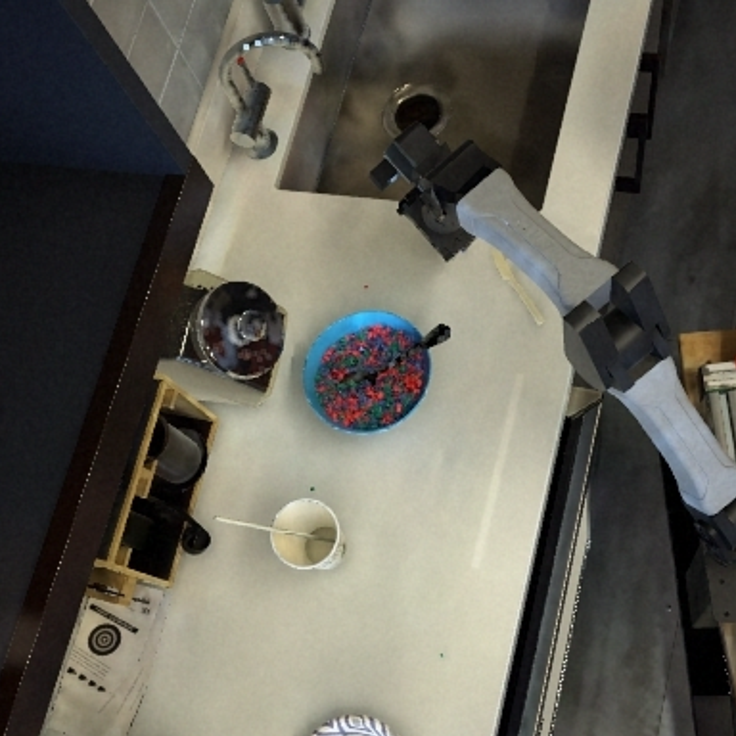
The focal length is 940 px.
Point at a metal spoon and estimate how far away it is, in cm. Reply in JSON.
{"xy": [437, 338], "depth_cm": 122.3}
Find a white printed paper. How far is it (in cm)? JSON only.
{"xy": [87, 721], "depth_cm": 129.5}
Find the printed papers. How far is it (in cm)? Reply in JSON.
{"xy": [110, 631], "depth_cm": 132.4}
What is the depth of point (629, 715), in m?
1.862
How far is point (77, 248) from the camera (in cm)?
75.0
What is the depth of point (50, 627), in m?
0.665
